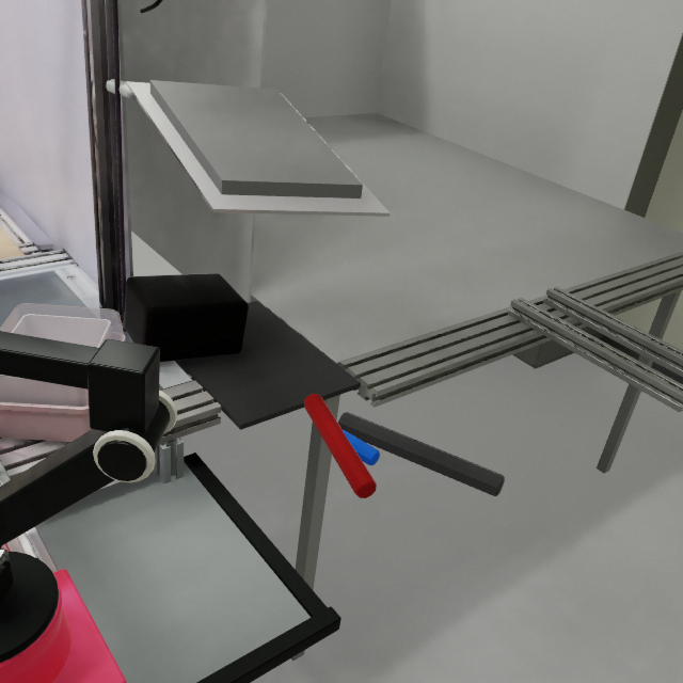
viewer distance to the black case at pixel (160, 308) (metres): 0.96
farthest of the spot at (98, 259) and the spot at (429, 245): spot at (429, 245)
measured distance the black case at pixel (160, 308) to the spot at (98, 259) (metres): 0.15
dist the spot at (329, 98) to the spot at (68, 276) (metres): 1.51
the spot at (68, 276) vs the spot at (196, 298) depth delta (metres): 0.19
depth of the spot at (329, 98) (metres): 2.45
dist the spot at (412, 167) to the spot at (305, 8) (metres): 0.66
